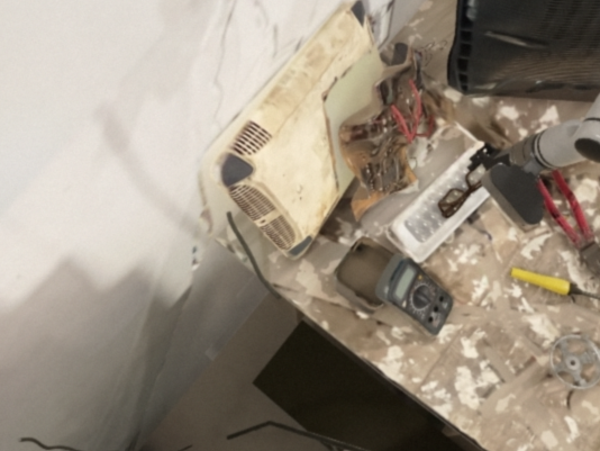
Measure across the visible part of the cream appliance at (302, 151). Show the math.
Actual span ≈ 35.2 cm
Edges: (249, 218), (379, 55)
Span in pixels = sqrt((379 - 249)^2 + (218 - 55)^2) = 208 px
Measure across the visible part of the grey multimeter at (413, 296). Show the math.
Actual span ≈ 7.7 cm
Edges: (399, 313), (430, 277)
Span in pixels = sqrt((430 - 399)^2 + (313 - 277)^2) = 48 px
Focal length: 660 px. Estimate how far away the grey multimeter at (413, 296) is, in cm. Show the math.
Distance from the camera = focal length * actual span / span in pixels = 660 * 7.7 / 48 = 105.9 cm
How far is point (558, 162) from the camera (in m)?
0.894
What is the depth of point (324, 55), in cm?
98.6
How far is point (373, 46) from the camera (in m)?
1.086
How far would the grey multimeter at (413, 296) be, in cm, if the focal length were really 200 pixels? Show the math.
Distance from the camera = focal length * actual span / span in pixels = 200 * 7.7 / 48 = 32.1 cm
